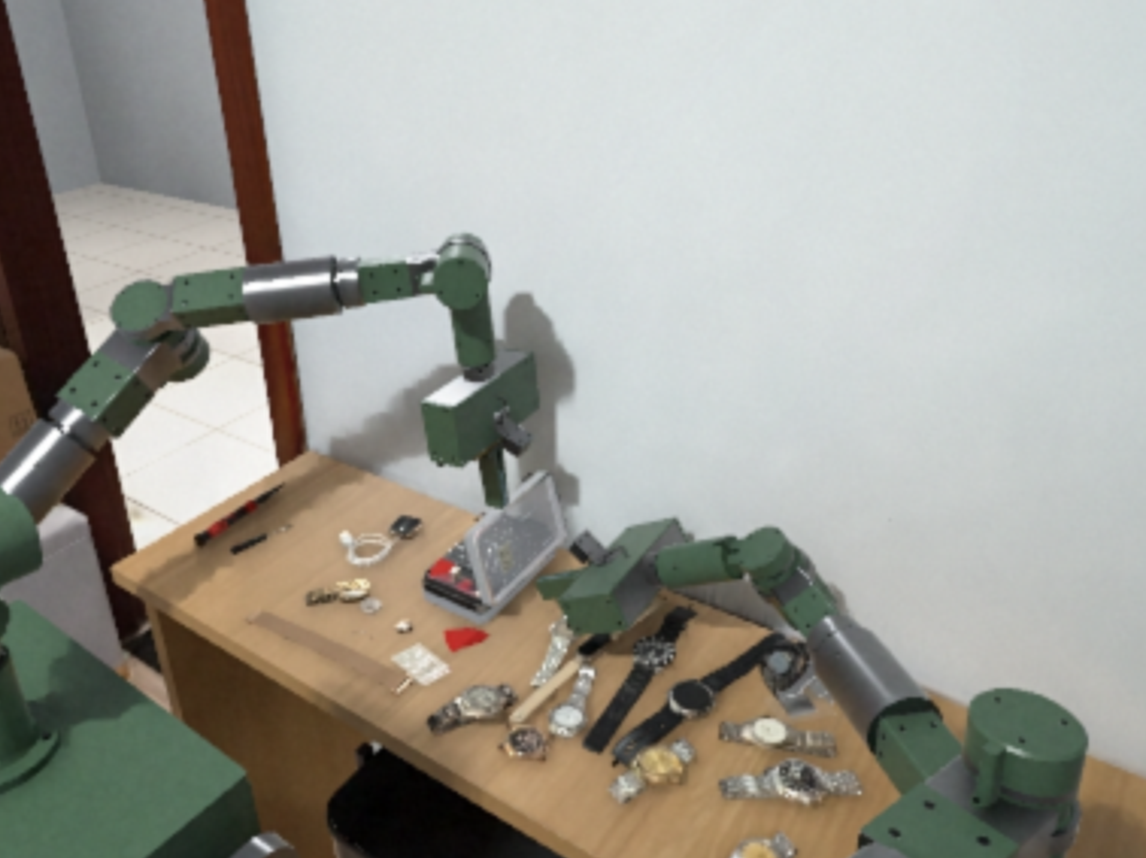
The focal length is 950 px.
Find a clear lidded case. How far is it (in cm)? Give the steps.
Pixel: (519, 532)
Opposite edges: (442, 609), (557, 494)
Span in the image = √((557 - 442)² + (609 - 494)²) = 163 px
True span ≈ 19.0 cm
Depth = focal length · true span / span in the image = 950 · 19.0 / 163 = 110.7 cm
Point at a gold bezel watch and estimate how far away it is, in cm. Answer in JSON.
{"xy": [644, 771], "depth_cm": 86.7}
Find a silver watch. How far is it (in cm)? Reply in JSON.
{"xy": [750, 853], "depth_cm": 79.1}
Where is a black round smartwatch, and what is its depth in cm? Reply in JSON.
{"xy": [677, 710], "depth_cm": 93.8}
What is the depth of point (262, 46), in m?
1.211
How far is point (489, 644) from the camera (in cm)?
105.3
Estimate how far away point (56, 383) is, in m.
2.031
